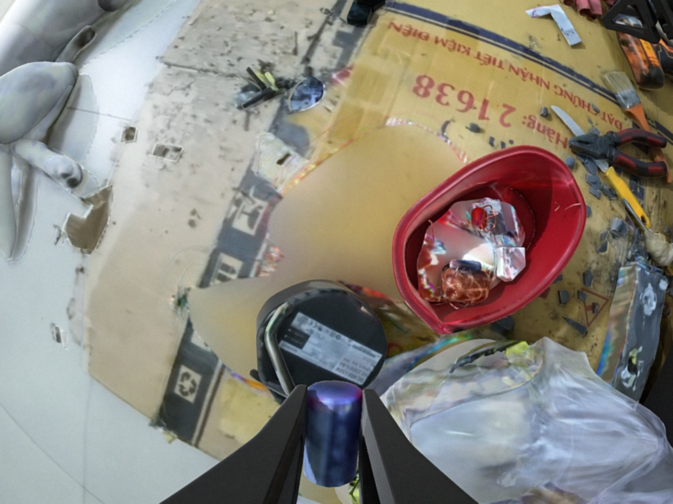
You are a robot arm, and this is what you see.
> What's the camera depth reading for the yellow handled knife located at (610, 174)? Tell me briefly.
Looks like 329 millimeters.
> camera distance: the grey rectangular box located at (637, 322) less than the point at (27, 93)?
Yes.
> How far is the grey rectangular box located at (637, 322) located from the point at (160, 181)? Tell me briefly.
approx 617 millimeters
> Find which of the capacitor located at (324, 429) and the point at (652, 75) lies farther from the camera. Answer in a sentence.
The point at (652, 75) lies farther out.
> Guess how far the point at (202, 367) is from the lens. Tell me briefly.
361 millimeters or so.
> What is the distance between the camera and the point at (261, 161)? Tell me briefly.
Maybe 378 millimeters.
